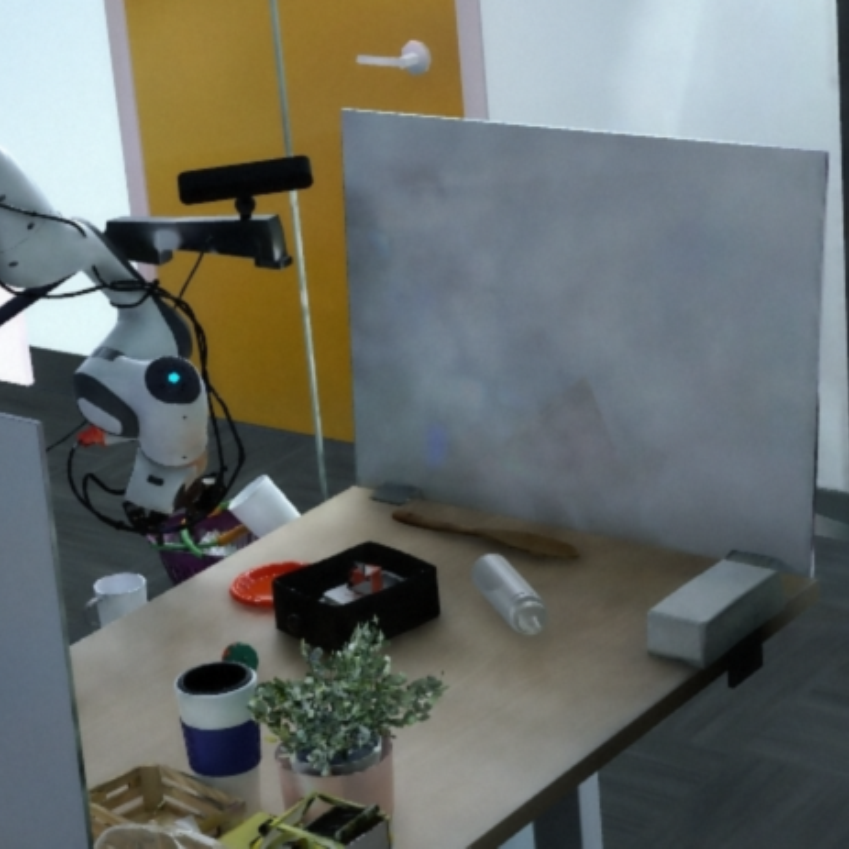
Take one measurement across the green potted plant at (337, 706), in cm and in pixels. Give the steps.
True size ≈ 14.7 cm
Endpoints: (288, 759), (386, 656)
Apparent size = √((386 - 288)² + (759 - 656)²) = 142 px
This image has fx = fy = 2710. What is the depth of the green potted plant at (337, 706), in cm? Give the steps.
Depth = focal length · true size / apparent size = 2710 · 14.7 / 142 = 280.5 cm
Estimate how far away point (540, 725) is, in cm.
309.0
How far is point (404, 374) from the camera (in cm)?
374.0
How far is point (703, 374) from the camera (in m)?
3.450
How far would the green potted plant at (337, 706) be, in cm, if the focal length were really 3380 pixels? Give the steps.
Depth = focal length · true size / apparent size = 3380 · 14.7 / 142 = 349.9 cm
